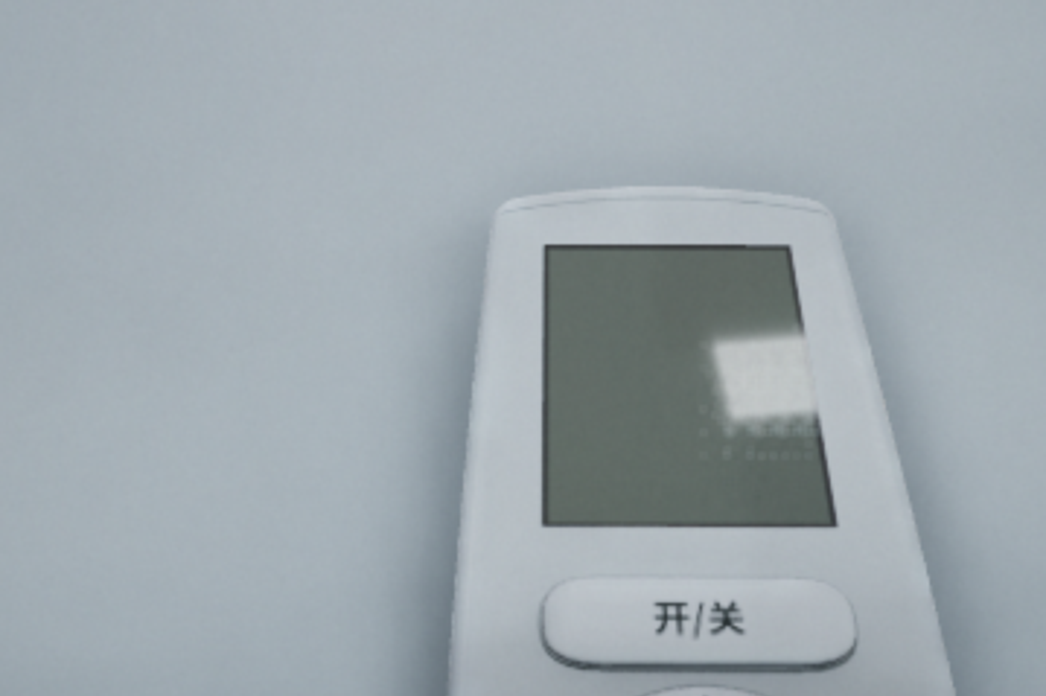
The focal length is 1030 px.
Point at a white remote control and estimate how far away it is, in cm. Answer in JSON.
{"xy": [624, 685], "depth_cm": 10.3}
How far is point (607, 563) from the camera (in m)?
0.110
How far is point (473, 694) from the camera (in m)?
0.102
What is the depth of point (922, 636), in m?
0.105
